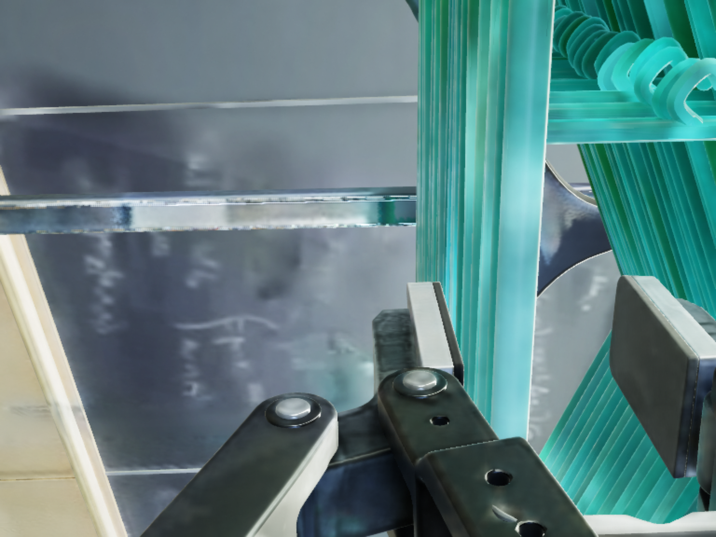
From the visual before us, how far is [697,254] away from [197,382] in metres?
1.802

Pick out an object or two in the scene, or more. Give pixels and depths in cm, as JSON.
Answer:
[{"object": "clothes rack", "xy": [249, 203], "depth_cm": 62.5}, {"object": "green hanger", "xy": [528, 92], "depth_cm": 17.6}]

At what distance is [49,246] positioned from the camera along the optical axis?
5.647 feet

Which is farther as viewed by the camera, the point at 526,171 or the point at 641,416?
the point at 526,171

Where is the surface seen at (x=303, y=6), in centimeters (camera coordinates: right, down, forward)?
(-9.1, -43.9, 141.5)

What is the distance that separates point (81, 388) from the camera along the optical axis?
198.9 cm

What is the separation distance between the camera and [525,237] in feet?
0.617

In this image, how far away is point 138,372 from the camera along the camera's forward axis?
196.0cm

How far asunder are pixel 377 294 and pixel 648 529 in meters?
1.730

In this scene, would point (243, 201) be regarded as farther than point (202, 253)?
No

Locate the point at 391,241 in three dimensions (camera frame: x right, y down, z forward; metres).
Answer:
(0.068, -0.055, 1.735)

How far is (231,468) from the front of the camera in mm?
105

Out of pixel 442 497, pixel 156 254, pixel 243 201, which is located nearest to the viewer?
pixel 442 497

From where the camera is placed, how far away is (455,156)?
26.1 cm

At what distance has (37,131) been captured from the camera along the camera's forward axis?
155.3 centimetres

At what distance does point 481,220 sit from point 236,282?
1591 mm

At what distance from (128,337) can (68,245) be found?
0.898ft

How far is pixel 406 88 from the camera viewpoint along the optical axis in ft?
4.970
